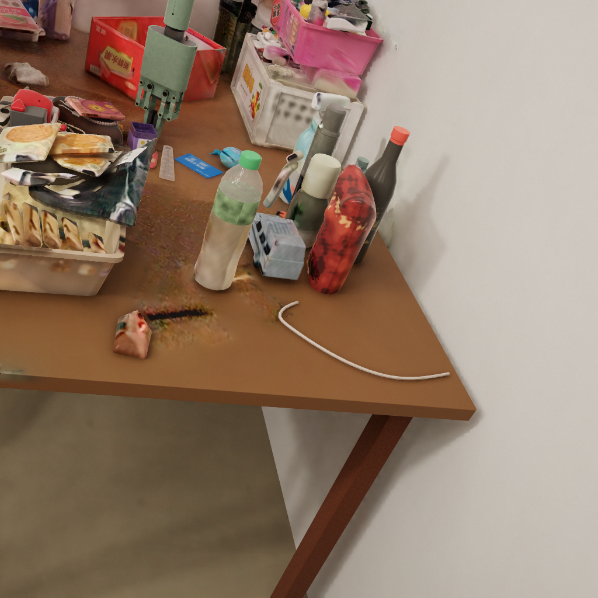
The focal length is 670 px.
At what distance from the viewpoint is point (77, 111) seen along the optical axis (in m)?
1.236

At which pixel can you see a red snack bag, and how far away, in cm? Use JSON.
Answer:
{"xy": [330, 273], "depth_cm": 112.5}

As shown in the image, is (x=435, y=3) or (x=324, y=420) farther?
(x=324, y=420)

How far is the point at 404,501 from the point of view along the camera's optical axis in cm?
123.1

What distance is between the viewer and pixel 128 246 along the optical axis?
1.073 meters

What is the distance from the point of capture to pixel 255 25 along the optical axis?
1.761 metres

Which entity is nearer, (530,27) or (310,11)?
(530,27)

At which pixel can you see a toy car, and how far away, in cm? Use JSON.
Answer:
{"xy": [273, 232], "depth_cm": 110.1}

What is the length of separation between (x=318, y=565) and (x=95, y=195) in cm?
86.6

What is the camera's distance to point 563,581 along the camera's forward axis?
2.841 feet

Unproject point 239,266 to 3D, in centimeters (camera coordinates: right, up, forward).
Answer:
(-10.1, 5.5, 113.2)

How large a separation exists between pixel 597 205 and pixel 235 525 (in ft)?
3.790

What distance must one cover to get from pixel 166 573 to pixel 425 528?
0.645 m

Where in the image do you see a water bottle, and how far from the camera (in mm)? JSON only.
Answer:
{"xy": [213, 266], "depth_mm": 1020}

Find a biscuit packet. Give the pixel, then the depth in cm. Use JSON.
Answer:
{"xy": [93, 142], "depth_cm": 104.6}

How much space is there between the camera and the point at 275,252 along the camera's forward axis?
1086 mm

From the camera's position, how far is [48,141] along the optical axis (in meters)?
0.999

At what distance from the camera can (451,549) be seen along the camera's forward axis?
1.088 m

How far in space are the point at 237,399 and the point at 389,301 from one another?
0.411 m

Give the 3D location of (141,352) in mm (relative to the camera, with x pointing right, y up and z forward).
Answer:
(-206, -70, 877)

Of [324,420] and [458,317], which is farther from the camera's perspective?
[324,420]
